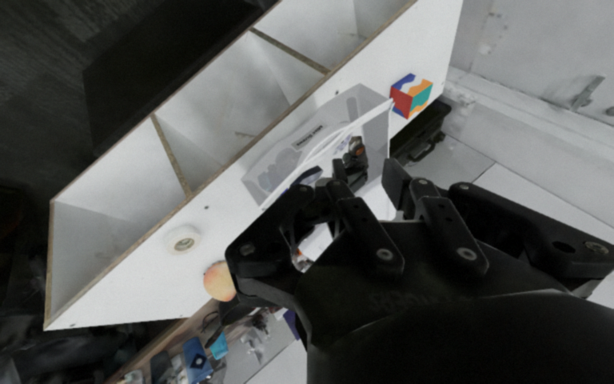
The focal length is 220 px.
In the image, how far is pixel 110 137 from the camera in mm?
512

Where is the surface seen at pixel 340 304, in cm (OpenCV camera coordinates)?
(1.0, 3.2, 6.3)

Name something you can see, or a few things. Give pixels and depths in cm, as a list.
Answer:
- masking tape roll (174,240): 36.0 cm
- cube (404,98): 44.7 cm
- dark grey container (163,360): 78.4 cm

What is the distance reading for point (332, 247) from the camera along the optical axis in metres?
0.084

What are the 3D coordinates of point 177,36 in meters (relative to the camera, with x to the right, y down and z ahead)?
(-0.358, -0.429, 0.616)

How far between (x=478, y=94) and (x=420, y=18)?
1.031 m

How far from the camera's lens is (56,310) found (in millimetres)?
368

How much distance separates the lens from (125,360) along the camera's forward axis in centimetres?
115.0

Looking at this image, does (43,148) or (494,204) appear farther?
(43,148)

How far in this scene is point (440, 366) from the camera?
0.031 m

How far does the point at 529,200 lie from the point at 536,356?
159.1 cm

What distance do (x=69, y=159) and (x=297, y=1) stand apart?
1083mm

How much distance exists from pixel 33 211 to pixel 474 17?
2.126 metres

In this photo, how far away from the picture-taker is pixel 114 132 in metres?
0.515

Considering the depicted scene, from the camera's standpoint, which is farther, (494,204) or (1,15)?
(1,15)

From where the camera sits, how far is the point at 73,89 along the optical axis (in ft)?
2.615

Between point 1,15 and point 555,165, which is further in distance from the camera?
point 555,165

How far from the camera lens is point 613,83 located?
80.6 centimetres
